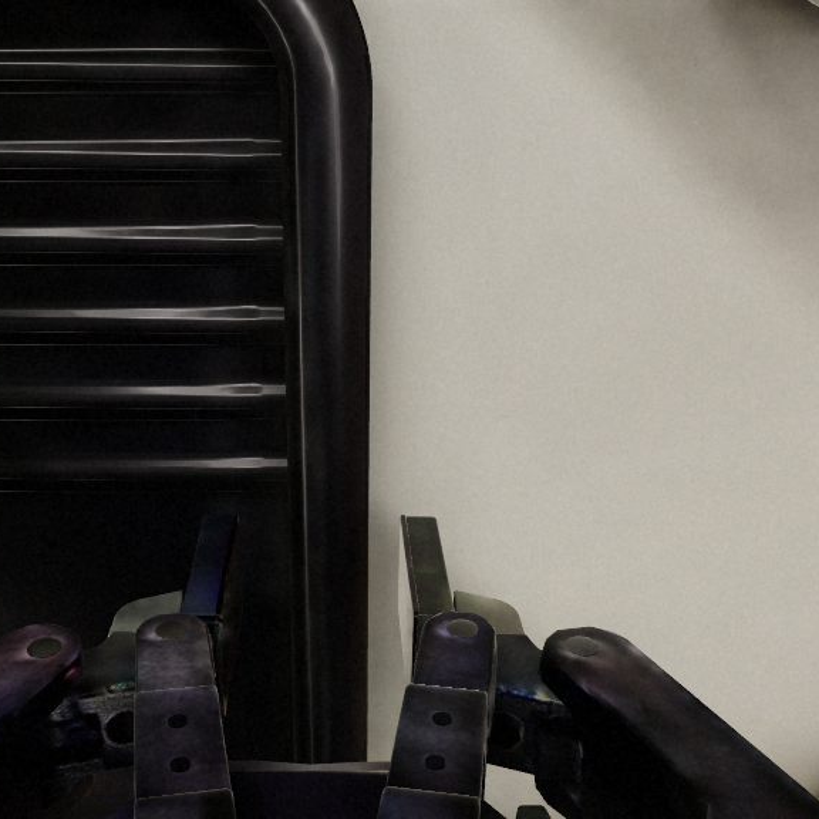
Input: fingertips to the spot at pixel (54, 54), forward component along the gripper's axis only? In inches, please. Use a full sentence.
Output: Along the tool axis, the spot at pixel (54, 54) sits beyond the tool tip by 1.2in.
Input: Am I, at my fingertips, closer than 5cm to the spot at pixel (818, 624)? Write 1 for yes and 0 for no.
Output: 0
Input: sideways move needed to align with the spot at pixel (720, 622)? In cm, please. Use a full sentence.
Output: Seen from the wrist camera, the spot at pixel (720, 622) is offset from the fingertips by 9.5cm right.
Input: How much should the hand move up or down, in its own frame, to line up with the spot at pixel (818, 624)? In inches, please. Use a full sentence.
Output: The up/down offset of the spot at pixel (818, 624) from the tool axis, in the gripper's own frame, is 1.4in down.
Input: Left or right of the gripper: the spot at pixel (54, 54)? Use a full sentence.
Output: For alignment with the spot at pixel (54, 54), the direction of travel is left.
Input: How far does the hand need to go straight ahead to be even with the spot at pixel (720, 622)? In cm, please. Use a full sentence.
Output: The approach-axis offset between the TCP and the spot at pixel (720, 622) is 3.2cm.
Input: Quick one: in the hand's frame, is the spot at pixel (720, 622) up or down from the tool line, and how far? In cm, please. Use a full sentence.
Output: The TCP, moving up or down in the gripper frame to center on the spot at pixel (720, 622), needs to go 3.5cm down.
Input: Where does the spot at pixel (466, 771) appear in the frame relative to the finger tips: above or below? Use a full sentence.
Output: In the frame, the spot at pixel (466, 771) is below the finger tips.
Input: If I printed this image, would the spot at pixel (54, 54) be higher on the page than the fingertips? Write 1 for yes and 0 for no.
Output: 1.
